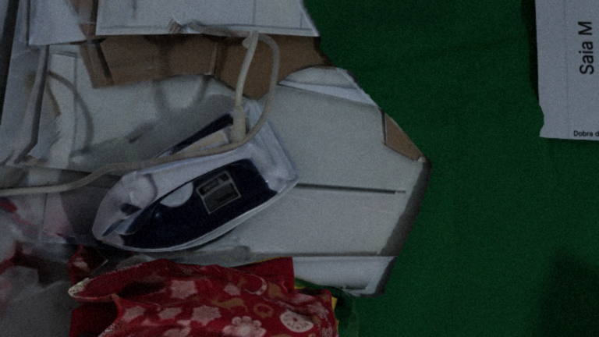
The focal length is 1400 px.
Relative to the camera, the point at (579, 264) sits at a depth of 1.48 m.
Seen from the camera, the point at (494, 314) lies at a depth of 1.46 m.
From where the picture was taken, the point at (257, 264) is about 1.41 m away.
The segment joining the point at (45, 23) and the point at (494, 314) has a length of 0.60 m.
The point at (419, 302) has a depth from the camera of 1.47 m.
